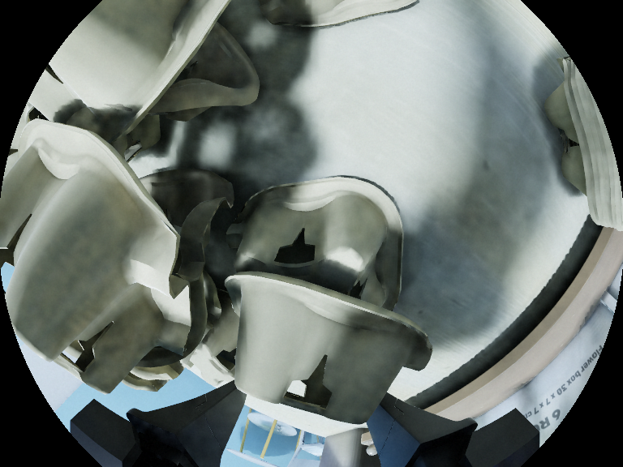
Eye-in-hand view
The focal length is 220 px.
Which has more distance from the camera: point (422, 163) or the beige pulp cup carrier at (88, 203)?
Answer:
Point (422, 163).
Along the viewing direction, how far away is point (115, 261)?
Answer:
36 mm.
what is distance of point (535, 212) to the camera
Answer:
92 mm.
